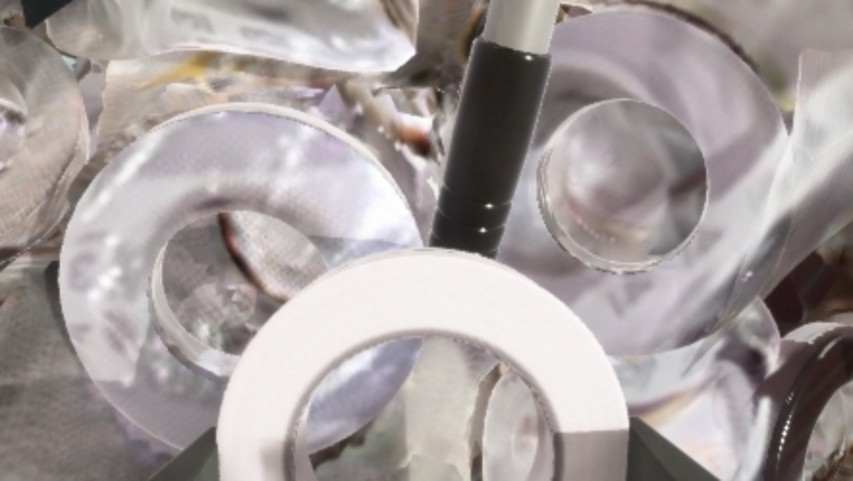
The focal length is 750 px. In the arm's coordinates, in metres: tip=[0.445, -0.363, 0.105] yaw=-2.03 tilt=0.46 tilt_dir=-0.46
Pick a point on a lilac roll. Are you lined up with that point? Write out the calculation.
Lilac roll: at (292, 155)
Where the gripper would land: (419, 384)
Gap right in the image: about -0.022 m
Gap up in the image: about 0.047 m
Image right, in the arm's axes = (cos(yaw), sin(yaw)) = (cos(-2.03), sin(-2.03)) = (-0.443, -0.896)
Image up, in the arm's axes = (-sin(yaw), cos(yaw)) = (0.896, -0.443)
Move = gap right * image right + gap up * image up = -0.022 * (-0.443, -0.896) + 0.047 * (0.896, -0.443) = (0.052, -0.001) m
Goal = tip + move = (0.445, -0.363) + (0.052, -0.001) = (0.497, -0.364) m
Length of the move = sqrt(0.052^2 + (-0.001)^2) = 0.052 m
Lined up (within 0.02 m)? 0.052 >= 0.02, so no
